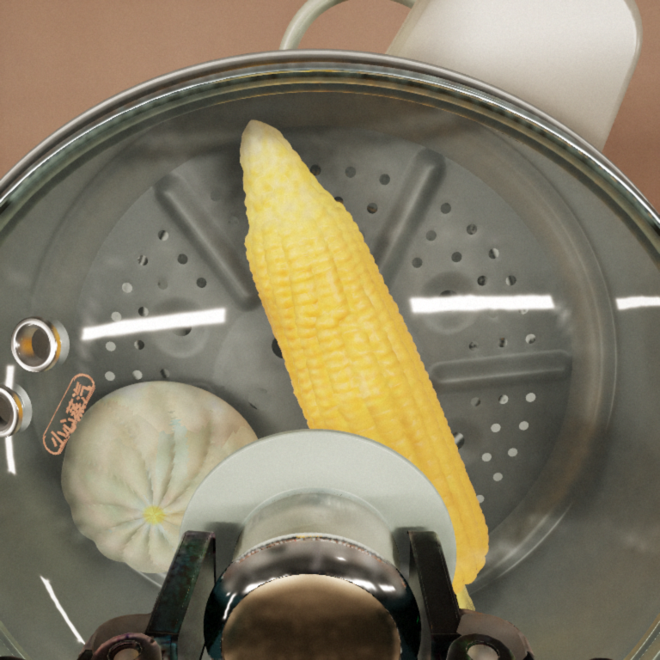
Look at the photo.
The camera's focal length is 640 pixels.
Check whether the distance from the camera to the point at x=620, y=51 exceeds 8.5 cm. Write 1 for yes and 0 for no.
1
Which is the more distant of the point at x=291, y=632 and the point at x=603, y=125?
The point at x=603, y=125.
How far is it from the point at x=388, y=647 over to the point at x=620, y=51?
Approximately 15.7 cm.
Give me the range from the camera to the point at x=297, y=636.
Approximately 13.0 cm.
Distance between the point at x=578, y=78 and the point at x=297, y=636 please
Approximately 15.4 cm.
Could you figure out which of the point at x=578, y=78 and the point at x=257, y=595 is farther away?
The point at x=578, y=78.
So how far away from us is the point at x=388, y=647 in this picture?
Approximately 13.2 cm.
